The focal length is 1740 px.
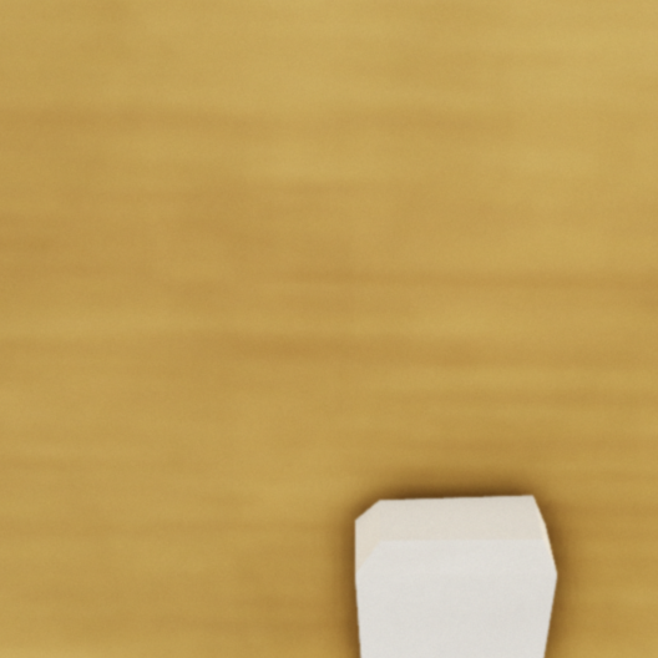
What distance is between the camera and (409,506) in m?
0.19

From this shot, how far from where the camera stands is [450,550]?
0.18 metres

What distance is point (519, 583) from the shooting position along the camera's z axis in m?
0.18

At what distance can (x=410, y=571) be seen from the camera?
0.18 meters

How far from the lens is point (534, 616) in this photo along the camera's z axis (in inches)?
7.21

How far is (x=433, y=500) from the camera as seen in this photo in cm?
19.2

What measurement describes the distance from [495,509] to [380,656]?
0.066 feet

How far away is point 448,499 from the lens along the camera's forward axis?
192 millimetres

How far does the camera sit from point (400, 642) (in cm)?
18.4

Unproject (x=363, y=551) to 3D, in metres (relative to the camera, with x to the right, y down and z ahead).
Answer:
(0.004, 0.024, 0.185)

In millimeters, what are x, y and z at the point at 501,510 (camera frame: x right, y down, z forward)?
(19, 20, 189)

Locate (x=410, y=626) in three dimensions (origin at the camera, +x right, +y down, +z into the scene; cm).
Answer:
(0.9, 3.1, 18.3)

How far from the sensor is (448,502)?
19.1 cm
